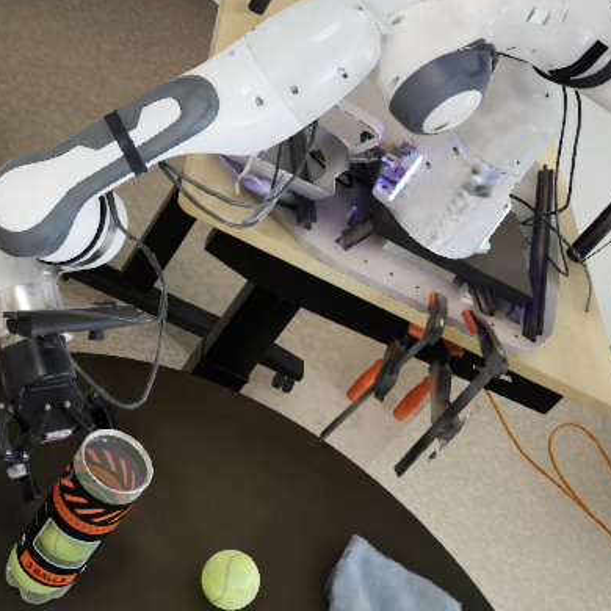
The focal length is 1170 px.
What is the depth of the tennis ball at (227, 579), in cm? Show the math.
Real size: about 6.5 cm
Edge pixels: (202, 579), (259, 579)
Size in the image = 259 - 202 = 57 px
Depth = focal length * real size / size in the image = 1170 * 6.5 / 57 = 133.4 cm
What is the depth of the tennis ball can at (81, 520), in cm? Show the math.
Real size: about 7.4 cm
Edge pixels: (47, 495), (106, 540)
Size in the image = sqrt((106 - 47)^2 + (540 - 495)^2) = 74 px
Depth = focal length * real size / size in the image = 1170 * 7.4 / 74 = 117.0 cm
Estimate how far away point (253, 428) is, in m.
1.595
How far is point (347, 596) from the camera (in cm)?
142.9
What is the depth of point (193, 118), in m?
1.106
